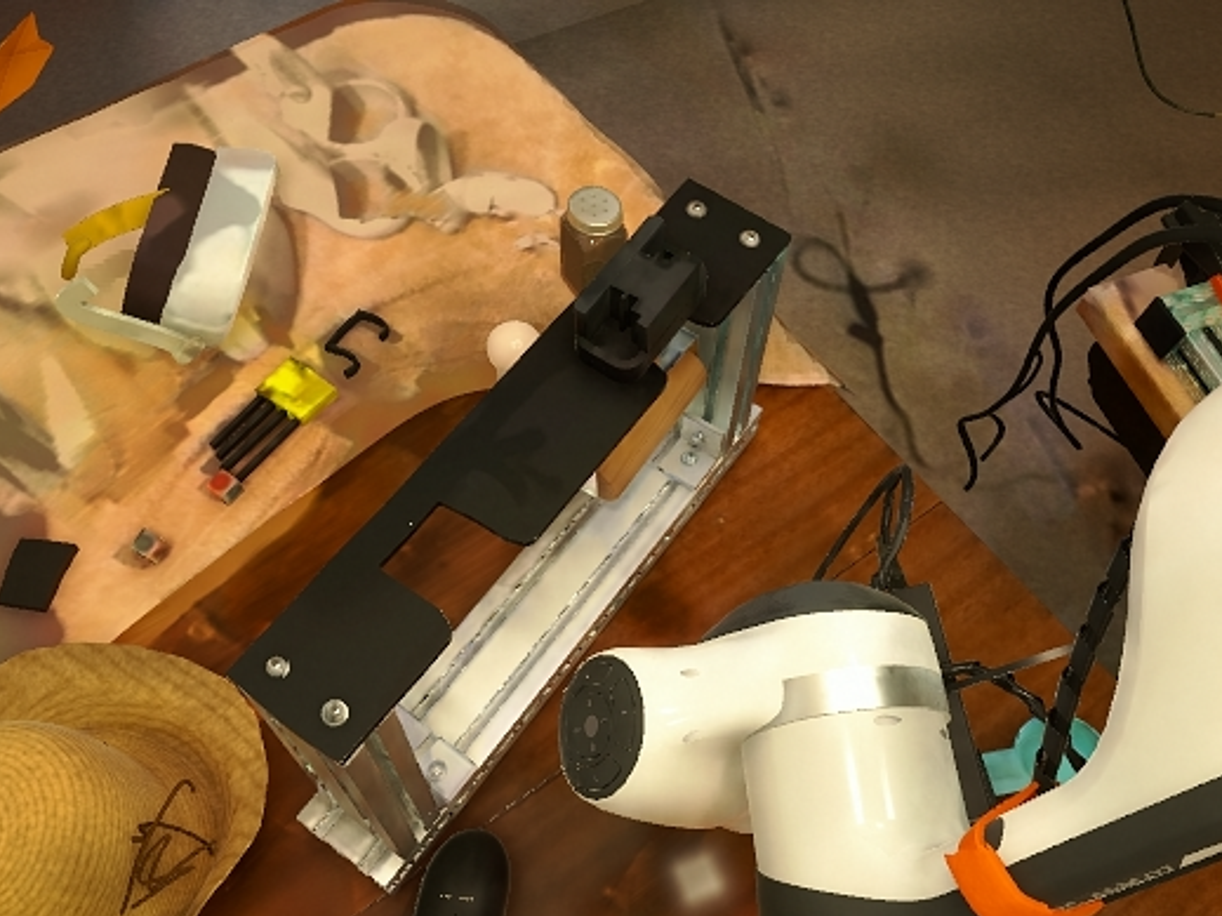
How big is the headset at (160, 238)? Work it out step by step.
Physical size: about 17.8 cm
Edge pixels: (127, 338), (192, 143)
Size in pixels = sqrt((192 - 127)^2 + (338 - 143)^2) = 206 px
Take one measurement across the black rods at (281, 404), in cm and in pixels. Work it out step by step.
Physical size: about 10.8 cm
Edge pixels: (219, 460), (316, 374)
Size in pixels = sqrt((316 - 219)^2 + (460 - 374)^2) = 130 px
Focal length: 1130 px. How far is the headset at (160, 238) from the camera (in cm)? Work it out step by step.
Distance = focal length * physical size / size in pixels = 1130 * 17.8 / 206 = 97.6 cm
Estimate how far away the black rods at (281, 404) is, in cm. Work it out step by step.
Distance = focal length * physical size / size in pixels = 1130 * 10.8 / 130 = 93.9 cm
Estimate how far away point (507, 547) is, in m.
0.91
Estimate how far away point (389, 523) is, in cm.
61.2
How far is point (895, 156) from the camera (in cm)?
215.8
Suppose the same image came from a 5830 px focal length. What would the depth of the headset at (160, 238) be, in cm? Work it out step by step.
Distance = focal length * physical size / size in pixels = 5830 * 17.8 / 206 = 503.8 cm
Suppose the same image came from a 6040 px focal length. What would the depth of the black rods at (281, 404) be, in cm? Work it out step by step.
Distance = focal length * physical size / size in pixels = 6040 * 10.8 / 130 = 501.8 cm
